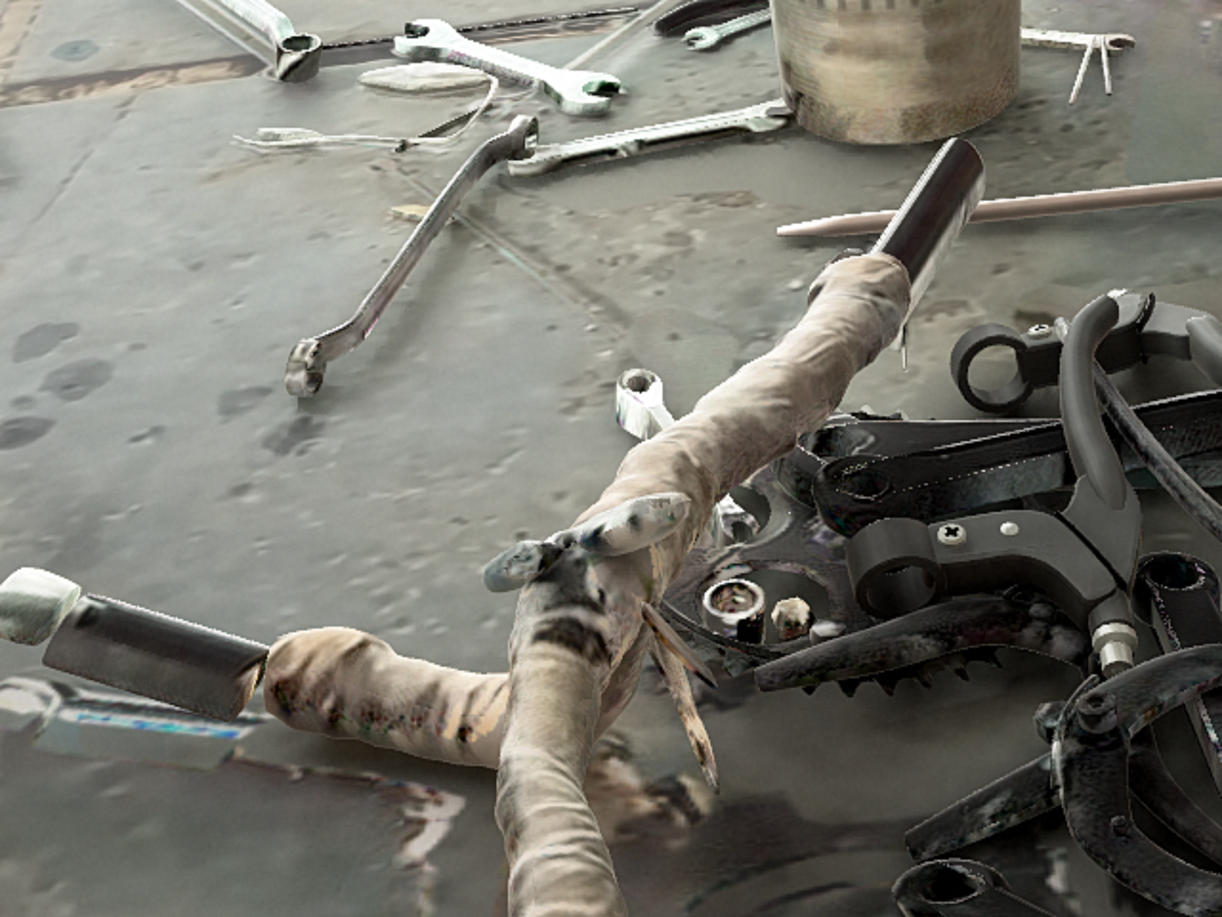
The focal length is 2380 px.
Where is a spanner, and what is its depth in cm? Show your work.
Location: (678, 136)
Edges: (508, 165), (792, 112)
Span in pixels = √((792 - 508)² + (165 - 112)²) = 289 px
Physical span ≈ 13.2 cm
Depth = focal length × physical span / span in pixels = 2380 × 13.2 / 289 = 108.7 cm
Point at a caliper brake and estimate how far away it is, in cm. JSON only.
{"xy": [1085, 772], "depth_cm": 68.4}
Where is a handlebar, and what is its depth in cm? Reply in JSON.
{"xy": [602, 575], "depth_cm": 69.1}
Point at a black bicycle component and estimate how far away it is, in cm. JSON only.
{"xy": [835, 644], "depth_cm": 74.0}
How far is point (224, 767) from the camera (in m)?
0.773
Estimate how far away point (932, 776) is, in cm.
72.7
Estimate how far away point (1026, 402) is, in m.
0.886
